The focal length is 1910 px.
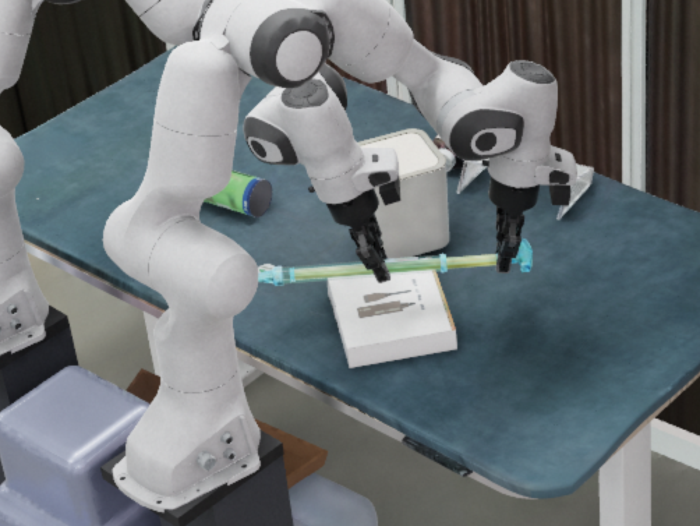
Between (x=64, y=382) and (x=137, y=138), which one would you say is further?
(x=137, y=138)

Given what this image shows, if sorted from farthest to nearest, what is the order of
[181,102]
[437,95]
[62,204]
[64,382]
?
[62,204], [64,382], [437,95], [181,102]

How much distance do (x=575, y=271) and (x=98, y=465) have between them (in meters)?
0.83

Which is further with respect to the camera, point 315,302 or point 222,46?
point 315,302

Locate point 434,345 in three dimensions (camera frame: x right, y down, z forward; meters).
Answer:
(0.129, 0.126, 2.929)

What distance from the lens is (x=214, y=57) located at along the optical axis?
2467 millimetres

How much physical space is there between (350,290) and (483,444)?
395mm

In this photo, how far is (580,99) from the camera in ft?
11.27

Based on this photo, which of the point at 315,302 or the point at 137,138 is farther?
the point at 137,138

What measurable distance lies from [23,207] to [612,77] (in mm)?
1064

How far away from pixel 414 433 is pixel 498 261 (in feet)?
1.03

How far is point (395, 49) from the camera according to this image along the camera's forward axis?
258.3 centimetres

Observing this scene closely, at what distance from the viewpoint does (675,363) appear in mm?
2865

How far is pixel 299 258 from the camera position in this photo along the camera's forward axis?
3.18 m

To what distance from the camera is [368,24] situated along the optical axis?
254.5 centimetres

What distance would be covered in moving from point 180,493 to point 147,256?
36.1 cm

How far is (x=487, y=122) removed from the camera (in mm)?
2716

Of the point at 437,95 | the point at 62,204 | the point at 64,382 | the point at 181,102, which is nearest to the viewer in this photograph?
the point at 181,102

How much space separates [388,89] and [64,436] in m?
1.18

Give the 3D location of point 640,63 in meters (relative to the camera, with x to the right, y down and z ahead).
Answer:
(0.496, -0.340, 3.255)

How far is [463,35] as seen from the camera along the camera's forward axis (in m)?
3.56

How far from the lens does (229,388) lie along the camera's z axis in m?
2.69

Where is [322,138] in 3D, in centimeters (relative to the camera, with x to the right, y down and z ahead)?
(-3.9, -17.9, 276.7)
